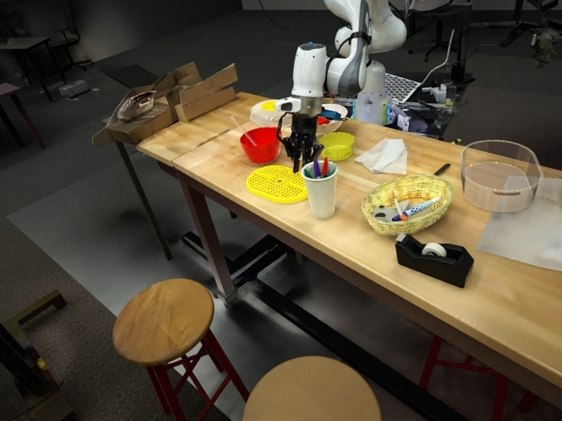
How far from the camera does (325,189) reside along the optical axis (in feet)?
3.178

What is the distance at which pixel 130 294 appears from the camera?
225.7cm

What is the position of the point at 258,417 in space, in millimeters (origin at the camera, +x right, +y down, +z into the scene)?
(-54, 505, 961)

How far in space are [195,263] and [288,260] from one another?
1.866ft

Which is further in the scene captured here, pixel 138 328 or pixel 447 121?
pixel 447 121

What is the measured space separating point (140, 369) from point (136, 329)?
0.744m

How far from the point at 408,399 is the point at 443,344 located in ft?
1.224

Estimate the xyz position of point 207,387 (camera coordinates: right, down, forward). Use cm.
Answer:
(-31.9, 77.2, 171.9)

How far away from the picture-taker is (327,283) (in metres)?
2.092

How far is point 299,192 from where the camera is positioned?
3.696 ft

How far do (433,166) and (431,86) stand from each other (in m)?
0.911

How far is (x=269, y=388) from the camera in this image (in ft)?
3.334

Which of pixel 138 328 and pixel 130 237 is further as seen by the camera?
pixel 130 237

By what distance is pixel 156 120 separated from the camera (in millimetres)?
1658

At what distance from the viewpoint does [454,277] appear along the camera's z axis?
2.571ft

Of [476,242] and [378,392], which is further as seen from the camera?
[378,392]

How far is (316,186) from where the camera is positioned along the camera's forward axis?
96.4 cm
